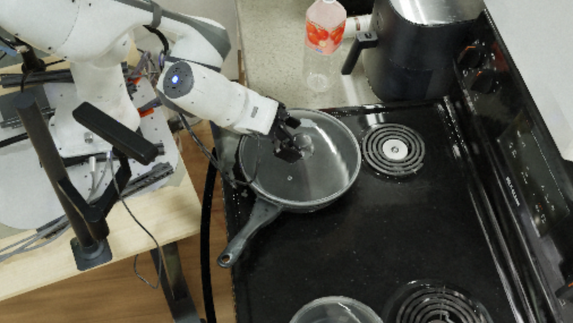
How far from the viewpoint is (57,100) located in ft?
5.488

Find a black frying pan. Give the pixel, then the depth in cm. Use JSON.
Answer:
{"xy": [258, 220], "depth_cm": 127.7}

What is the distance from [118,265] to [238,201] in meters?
1.059

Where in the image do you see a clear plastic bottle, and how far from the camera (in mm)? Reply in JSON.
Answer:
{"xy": [319, 66], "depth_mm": 1562}

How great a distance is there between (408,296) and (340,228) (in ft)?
0.659

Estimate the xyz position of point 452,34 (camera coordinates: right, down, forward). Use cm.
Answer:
(37.3, -28.5, 141.7)

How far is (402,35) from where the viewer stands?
1.436 meters

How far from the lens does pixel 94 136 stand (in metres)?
1.528

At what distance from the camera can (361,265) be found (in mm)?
1311

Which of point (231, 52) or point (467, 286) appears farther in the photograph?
point (231, 52)

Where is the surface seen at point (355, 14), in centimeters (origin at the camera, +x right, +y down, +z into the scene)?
(19.5, -41.8, 179.0)

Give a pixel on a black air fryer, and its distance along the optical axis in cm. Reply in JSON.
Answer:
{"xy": [401, 87], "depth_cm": 154.9}

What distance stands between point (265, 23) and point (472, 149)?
70.4 cm

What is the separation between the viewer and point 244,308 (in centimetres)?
123.6

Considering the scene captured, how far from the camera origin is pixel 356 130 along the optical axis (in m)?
1.517

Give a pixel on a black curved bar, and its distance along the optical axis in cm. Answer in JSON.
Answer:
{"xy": [204, 238], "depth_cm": 140.8}

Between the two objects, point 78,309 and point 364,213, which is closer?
point 364,213

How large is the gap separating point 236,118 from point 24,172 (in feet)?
2.216

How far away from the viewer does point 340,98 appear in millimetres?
1644

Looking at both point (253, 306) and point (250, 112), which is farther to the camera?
point (253, 306)

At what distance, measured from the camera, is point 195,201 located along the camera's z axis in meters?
1.520
